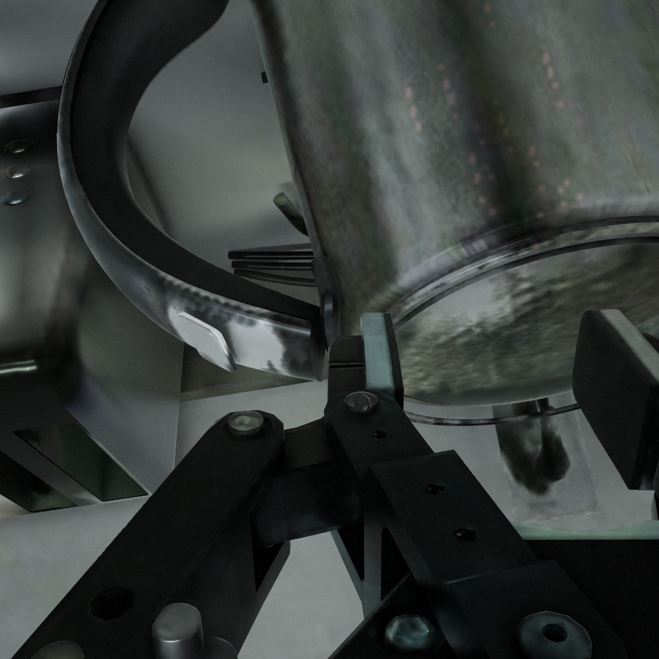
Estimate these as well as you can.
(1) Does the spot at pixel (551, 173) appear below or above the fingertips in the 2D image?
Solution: above
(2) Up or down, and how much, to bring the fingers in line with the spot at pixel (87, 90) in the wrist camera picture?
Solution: 3.8 centimetres up
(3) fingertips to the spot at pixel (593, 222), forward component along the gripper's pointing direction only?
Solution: 1.3 centimetres
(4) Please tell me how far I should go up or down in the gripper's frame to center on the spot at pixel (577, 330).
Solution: 1.2 centimetres down
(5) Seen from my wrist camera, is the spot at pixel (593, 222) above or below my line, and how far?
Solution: 2.5 centimetres up
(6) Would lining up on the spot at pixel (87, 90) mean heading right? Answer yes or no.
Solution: no
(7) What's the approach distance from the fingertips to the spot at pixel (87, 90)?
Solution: 12.6 centimetres
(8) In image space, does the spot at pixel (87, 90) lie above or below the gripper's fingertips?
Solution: above
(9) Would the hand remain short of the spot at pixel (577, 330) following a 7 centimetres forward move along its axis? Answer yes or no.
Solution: no
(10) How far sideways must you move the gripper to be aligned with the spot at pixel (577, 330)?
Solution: 3.4 centimetres right
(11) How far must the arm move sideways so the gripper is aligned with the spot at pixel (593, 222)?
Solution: 2.5 centimetres right
